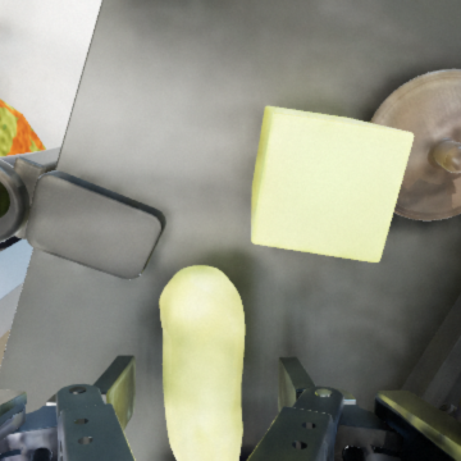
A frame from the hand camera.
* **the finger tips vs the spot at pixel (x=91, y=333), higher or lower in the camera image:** lower
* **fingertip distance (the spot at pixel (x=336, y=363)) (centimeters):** 5
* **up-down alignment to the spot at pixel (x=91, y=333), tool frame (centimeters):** up: 2
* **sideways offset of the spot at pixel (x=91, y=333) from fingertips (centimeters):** left: 5
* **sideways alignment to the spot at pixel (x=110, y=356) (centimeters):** left: 4
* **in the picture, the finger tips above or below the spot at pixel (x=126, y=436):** above
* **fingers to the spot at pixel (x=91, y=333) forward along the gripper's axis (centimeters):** 1
